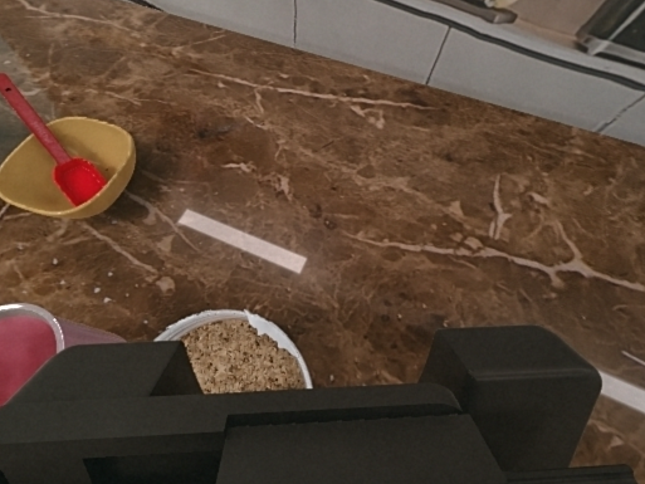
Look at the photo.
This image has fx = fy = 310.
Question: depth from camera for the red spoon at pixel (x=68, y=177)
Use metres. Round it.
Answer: 0.26 m.

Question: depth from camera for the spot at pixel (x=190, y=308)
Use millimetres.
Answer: The spot at pixel (x=190, y=308) sits about 235 mm away.

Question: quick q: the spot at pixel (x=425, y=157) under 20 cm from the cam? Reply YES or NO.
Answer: NO.

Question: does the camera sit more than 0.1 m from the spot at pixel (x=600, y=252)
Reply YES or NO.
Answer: YES.

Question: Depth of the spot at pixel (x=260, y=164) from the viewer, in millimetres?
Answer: Depth: 293 mm.

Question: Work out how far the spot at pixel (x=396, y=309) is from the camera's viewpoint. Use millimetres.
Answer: Estimated at 241 mm.

